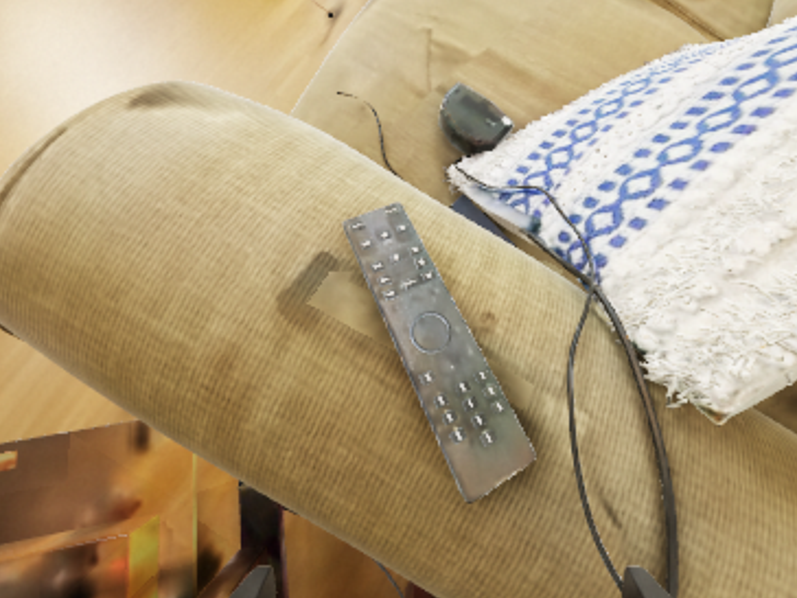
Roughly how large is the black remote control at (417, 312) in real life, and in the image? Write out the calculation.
True size ~ 16.8 cm
Edge pixels: (367, 212), (502, 481)
Size in the image = sqrt((502 - 367)**2 + (481 - 212)**2) = 301 px
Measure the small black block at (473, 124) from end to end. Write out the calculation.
True size ~ 9.4 cm
Edge pixels: (444, 95), (496, 147)
Size in the image = sqrt((496 - 444)**2 + (147 - 95)**2) = 74 px
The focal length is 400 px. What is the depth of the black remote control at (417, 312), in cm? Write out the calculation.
Distance = focal length * true size / size in the image = 400 * 16.8 / 301 = 22.3 cm
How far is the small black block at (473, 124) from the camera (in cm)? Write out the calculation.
Distance = focal length * true size / size in the image = 400 * 9.4 / 74 = 50.8 cm
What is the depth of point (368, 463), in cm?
23.1
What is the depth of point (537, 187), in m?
0.40
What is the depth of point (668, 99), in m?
0.38
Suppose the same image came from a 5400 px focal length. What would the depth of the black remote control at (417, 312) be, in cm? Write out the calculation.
Distance = focal length * true size / size in the image = 5400 * 16.8 / 301 = 301.4 cm
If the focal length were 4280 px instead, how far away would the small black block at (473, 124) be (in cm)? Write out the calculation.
Distance = focal length * true size / size in the image = 4280 * 9.4 / 74 = 543.7 cm
